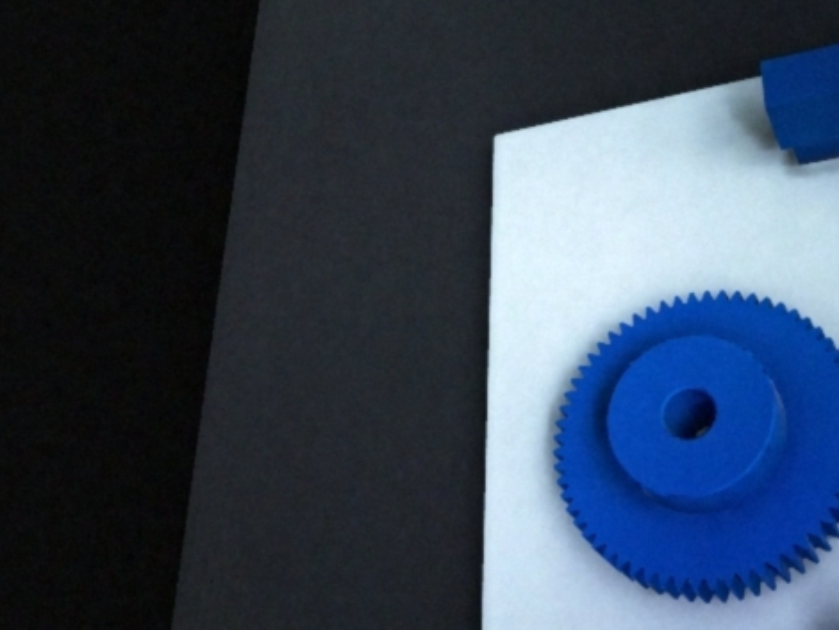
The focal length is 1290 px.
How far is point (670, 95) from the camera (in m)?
0.316
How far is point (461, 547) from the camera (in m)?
0.283
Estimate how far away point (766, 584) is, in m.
0.242
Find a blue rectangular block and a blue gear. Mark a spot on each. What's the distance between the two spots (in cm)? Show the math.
Blue rectangular block: pixel (827, 93), depth ≈ 26.0 cm
Blue gear: pixel (738, 366), depth ≈ 24.7 cm
Gap across the image ≈ 5.8 cm
Depth gap = 26.0 − 24.7 = 1.3 cm
Distance = √(gap across the image² + depth gap²) = √(5.8² + 1.3²) = 5.9 cm
